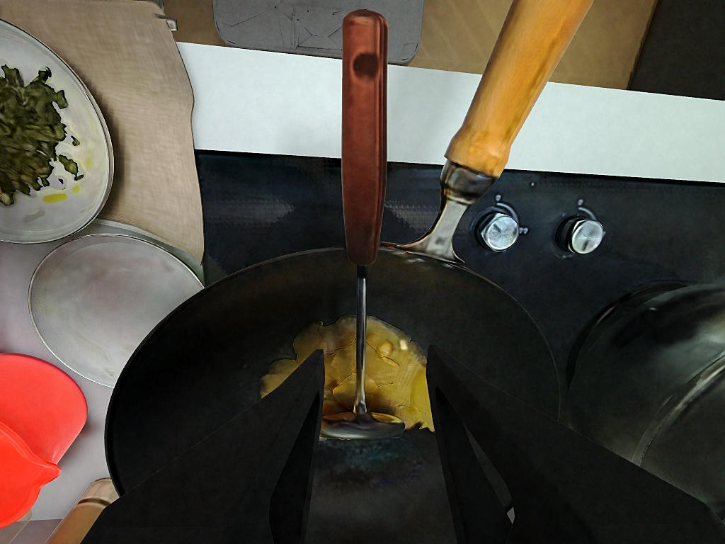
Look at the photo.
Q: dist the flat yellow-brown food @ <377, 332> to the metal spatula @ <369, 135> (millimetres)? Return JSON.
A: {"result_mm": 210}
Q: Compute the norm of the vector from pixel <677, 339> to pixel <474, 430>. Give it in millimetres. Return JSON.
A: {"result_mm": 363}
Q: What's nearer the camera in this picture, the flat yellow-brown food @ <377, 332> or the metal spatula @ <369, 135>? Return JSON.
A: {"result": "metal spatula"}
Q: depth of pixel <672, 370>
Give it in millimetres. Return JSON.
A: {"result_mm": 286}
